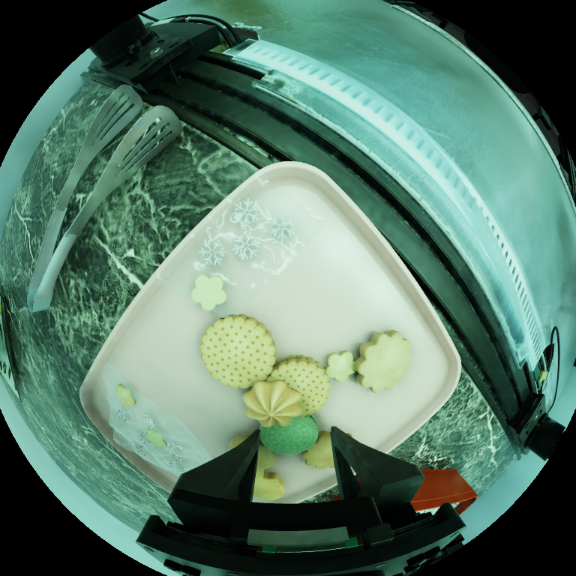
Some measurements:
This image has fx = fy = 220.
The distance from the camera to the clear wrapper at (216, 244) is 11.2cm.
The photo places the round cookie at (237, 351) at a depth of 11.8cm.
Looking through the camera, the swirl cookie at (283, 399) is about 11.0cm away.
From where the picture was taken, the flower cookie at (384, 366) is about 12.0cm away.
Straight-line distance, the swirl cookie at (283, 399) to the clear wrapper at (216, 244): 9.5cm.
